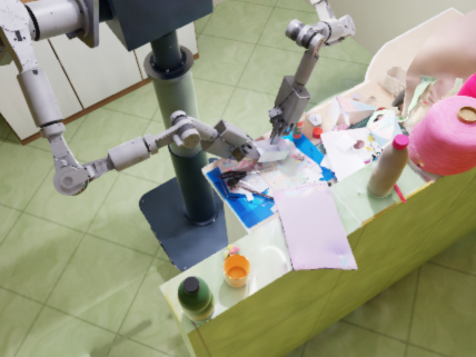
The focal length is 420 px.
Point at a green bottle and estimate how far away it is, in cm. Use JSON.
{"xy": [191, 304], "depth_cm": 78.1}
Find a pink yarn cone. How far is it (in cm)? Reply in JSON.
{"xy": [460, 147], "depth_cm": 89.5}
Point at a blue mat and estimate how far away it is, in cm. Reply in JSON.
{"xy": [249, 218], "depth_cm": 123.8}
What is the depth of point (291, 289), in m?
1.06
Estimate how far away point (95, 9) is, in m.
0.99
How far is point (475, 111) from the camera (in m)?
0.91
